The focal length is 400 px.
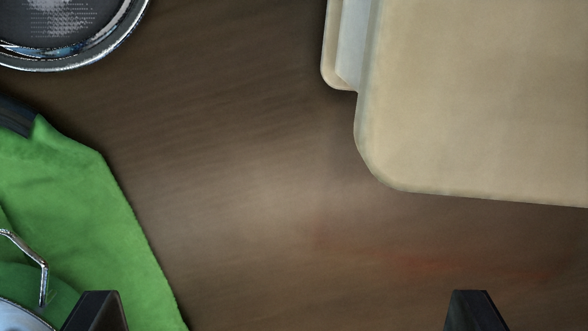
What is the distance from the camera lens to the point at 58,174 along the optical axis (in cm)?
16.8

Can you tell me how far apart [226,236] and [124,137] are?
2.39 inches

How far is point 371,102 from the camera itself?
0.175 feet

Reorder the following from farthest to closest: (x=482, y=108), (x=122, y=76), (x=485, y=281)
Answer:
(x=485, y=281) > (x=122, y=76) > (x=482, y=108)

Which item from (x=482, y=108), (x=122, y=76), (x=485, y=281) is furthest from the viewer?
(x=485, y=281)

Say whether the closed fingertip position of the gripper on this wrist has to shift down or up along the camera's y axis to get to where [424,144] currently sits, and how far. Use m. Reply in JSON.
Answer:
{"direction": "up", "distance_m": 0.037}

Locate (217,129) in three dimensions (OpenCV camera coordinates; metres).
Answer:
(-0.032, -0.015, 0.167)

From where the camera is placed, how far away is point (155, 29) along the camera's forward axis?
0.155 meters

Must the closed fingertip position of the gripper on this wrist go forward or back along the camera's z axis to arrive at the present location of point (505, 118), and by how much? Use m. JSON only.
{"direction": "back", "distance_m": 0.064}

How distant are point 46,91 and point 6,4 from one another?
33 millimetres

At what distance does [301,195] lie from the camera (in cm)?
17.6

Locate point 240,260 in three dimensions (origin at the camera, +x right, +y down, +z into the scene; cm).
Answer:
(-2.4, 4.3, 18.5)

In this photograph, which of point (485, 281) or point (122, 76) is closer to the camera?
point (122, 76)

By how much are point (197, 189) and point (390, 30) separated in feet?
0.454

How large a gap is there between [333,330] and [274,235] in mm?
59

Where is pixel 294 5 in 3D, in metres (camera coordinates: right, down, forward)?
(0.000, -0.061, 0.152)

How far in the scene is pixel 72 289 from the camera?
179 mm

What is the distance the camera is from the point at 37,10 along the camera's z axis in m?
0.151

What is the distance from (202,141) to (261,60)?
1.63 inches

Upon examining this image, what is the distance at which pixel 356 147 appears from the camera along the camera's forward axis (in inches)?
6.66

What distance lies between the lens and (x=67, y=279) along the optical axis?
18.7 centimetres

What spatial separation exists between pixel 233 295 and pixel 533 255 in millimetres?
140

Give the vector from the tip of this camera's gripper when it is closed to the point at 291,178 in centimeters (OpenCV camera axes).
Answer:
(0.1, -2.9, 5.6)

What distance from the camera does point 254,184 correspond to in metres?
0.174

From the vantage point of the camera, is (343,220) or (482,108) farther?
(343,220)

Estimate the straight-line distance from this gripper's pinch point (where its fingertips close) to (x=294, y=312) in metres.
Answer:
0.084
